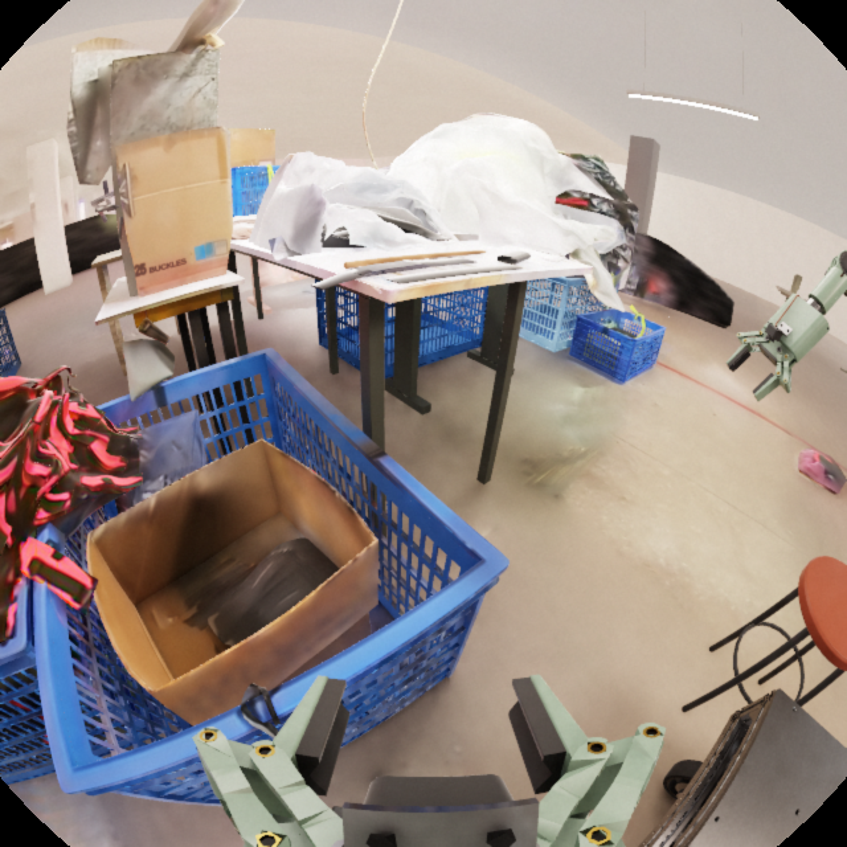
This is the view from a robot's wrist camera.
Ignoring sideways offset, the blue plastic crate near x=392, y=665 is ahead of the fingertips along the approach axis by 318 mm.
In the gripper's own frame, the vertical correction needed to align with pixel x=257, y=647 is 140 mm down.
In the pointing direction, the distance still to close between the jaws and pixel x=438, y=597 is 278 mm.
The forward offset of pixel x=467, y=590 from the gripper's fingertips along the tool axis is 286 mm.
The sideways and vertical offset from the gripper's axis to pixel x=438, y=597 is 15 mm right and 62 mm down.
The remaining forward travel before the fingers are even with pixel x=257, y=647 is 258 mm.
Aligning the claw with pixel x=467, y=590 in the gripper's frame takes 50 mm right and 57 mm down.
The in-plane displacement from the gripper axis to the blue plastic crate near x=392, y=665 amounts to 44 mm left and 182 mm down.
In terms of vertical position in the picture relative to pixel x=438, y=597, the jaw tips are further down.
